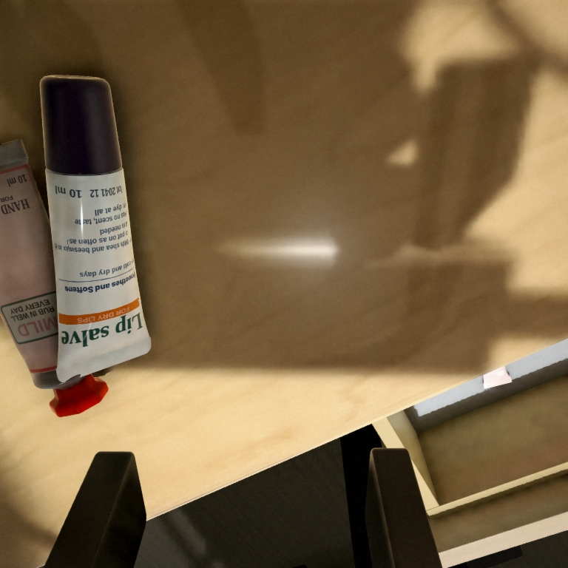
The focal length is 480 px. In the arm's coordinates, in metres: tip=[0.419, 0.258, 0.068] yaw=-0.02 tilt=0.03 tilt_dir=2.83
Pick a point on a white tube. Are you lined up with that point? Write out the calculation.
White tube: pixel (89, 293)
Spot straight below the gripper: (269, 329)
Gap right in the image: about -0.047 m
Gap up in the image: about 0.022 m
Image right, in the arm's axes = (cos(yaw), sin(yaw)) = (cos(-0.02), sin(-0.02)) = (1.000, -0.020)
Image up, in the arm's axes = (-sin(yaw), cos(yaw)) = (0.020, 1.000)
Move = gap right * image right + gap up * image up = -0.047 * (1.000, -0.020) + 0.022 * (0.020, 1.000) = (-0.047, 0.023) m
New position = tip + move = (0.419, 0.258) + (-0.047, 0.023) = (0.372, 0.281) m
Length of the move = sqrt((-0.047)^2 + 0.023^2) = 0.052 m
Lined up (within 0.02 m)? 0.052 >= 0.02, so no
